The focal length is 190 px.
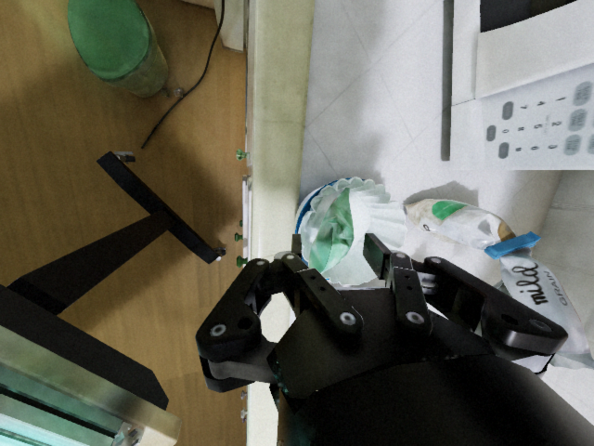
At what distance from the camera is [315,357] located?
0.217 feet

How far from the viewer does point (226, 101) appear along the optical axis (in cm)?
97.4

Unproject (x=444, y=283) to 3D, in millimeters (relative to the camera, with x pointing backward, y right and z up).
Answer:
(-122, 92, -38)

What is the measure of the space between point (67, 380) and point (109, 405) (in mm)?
67

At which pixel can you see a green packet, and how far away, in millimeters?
[334, 238], 156 millimeters

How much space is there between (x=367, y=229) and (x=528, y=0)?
23.8 cm

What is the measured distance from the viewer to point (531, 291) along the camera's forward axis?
200 millimetres

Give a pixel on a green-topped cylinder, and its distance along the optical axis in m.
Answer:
(96, 31), 0.637 m

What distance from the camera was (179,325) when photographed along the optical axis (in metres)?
1.201

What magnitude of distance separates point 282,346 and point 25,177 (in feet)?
4.724

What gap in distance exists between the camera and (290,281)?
12.3 cm

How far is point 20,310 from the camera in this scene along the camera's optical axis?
0.950 feet

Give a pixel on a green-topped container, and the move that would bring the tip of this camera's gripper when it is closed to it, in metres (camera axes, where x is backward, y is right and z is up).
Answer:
[154, 74], offset (-0.622, -0.612, 0.622)

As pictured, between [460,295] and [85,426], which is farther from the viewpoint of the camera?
[85,426]

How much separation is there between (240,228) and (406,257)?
1100 millimetres

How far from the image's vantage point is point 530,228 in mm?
377

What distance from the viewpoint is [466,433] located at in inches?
1.17

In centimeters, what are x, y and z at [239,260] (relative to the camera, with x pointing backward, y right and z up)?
(-53.7, -15.7, -10.4)

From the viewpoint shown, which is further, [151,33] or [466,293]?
[151,33]

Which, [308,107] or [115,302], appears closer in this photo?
[308,107]
